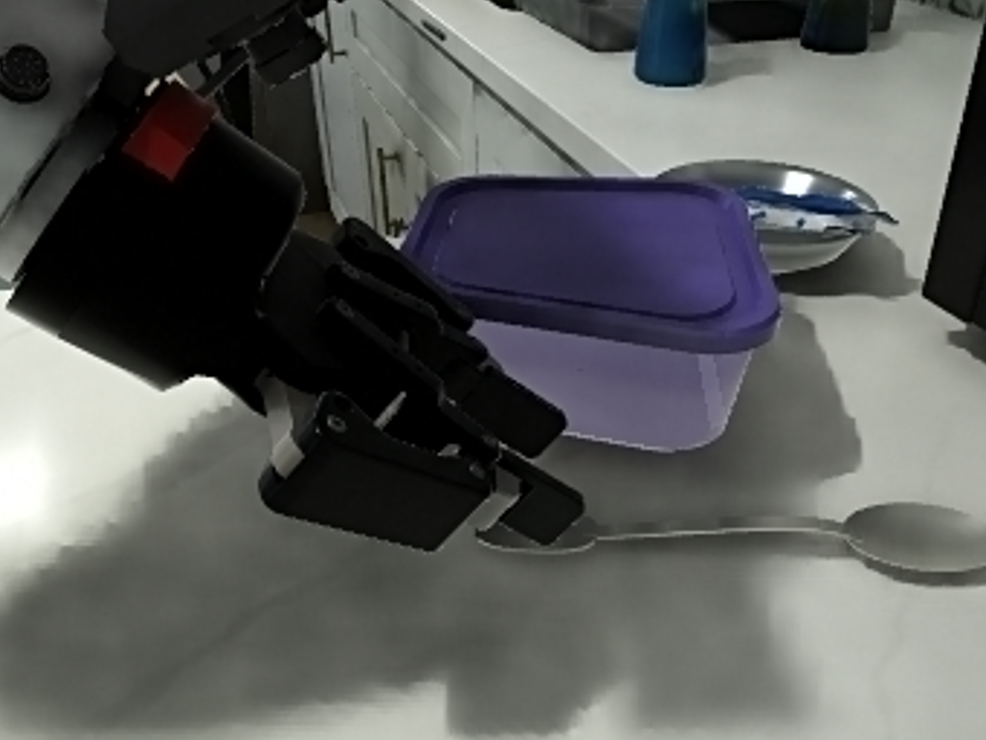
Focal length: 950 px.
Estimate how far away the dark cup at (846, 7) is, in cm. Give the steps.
True span ≈ 6.3 cm
Edges: (809, 5), (869, 9)
Apparent span = √((869 − 809)² + (9 − 5)²) = 60 px
Distance from the camera = focal length × true span ÷ apparent span = 950 × 6.3 ÷ 60 = 99.8 cm
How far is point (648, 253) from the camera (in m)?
0.409
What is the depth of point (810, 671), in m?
0.303
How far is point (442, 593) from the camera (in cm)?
32.8
